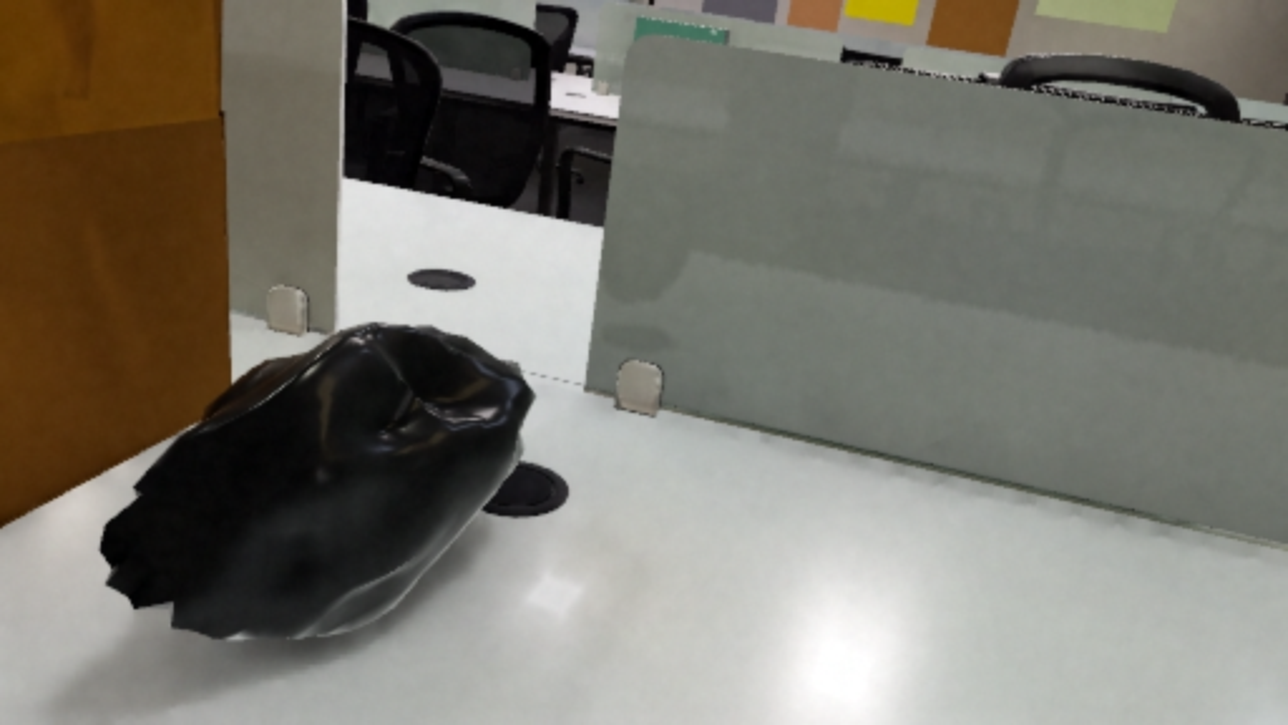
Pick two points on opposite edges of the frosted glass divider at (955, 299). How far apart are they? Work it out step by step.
True size ≈ 29.6 cm
Edges: (931, 463), (988, 86)
Apparent size = √((988 − 931)² + (463 − 86)²) = 381 px
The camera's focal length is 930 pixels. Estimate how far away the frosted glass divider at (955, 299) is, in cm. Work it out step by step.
Distance = focal length × true size / apparent size = 930 × 29.6 / 381 = 72.3 cm
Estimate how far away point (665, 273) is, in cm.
76.4
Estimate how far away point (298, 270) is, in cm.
84.5
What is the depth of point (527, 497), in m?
0.64
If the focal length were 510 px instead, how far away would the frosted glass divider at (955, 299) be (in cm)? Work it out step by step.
Distance = focal length × true size / apparent size = 510 × 29.6 / 381 = 39.6 cm
